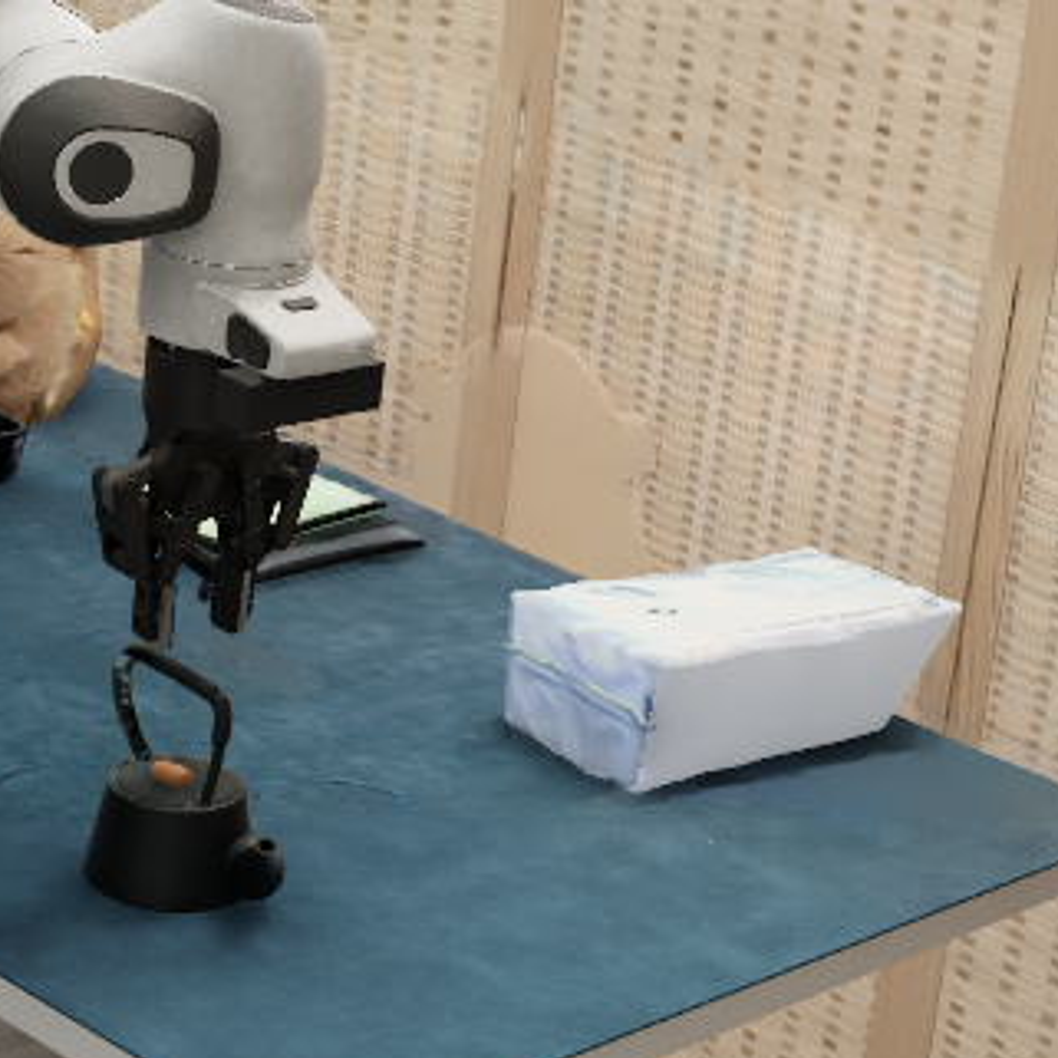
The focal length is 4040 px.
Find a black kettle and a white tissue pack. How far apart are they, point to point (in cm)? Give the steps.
Black kettle: at (189, 868), depth ~ 213.3 cm
White tissue pack: at (627, 657), depth ~ 232.4 cm
Gap in the image plane ~ 27.0 cm
Depth gap = 232.4 - 213.3 = 19.1 cm
Straight-line distance = sqrt(gap in the image plane**2 + depth gap**2) = sqrt(27.0**2 + 19.1**2) = 33.1 cm
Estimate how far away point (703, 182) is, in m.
3.048
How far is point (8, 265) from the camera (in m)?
2.810
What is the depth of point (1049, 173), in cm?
277.8
